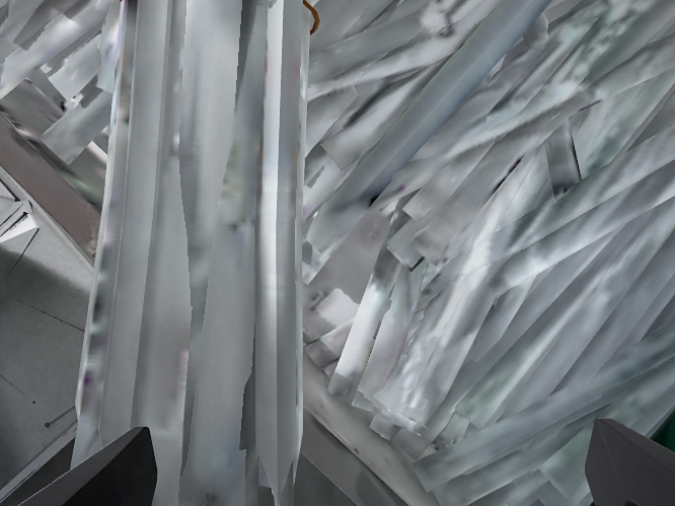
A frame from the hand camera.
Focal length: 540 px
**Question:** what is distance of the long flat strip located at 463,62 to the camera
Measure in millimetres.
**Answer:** 340

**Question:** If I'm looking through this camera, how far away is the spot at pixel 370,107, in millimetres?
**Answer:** 358

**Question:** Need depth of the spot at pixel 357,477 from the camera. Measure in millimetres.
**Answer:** 330

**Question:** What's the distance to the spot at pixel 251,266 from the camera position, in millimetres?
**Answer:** 147

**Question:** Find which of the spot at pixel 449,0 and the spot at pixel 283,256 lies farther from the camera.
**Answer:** spot at pixel 449,0

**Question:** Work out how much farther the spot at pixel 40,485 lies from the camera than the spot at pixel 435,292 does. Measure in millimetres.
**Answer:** 390

